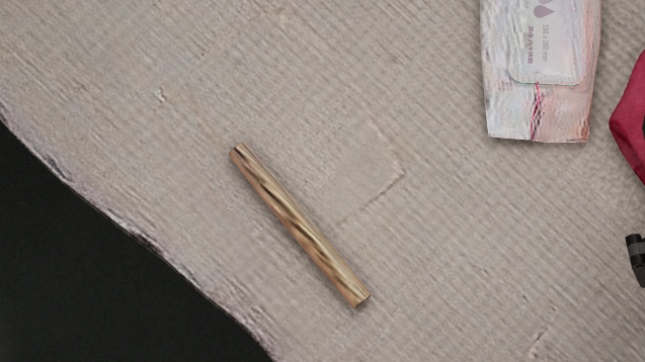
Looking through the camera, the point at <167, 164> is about 1.8 m away.
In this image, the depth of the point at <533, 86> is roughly 1.8 m.
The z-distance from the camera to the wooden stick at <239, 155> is 1.8 m.
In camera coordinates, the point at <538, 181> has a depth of 1.8 m.
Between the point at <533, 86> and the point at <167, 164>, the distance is 0.3 m.
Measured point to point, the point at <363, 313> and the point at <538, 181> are 0.2 m apart.
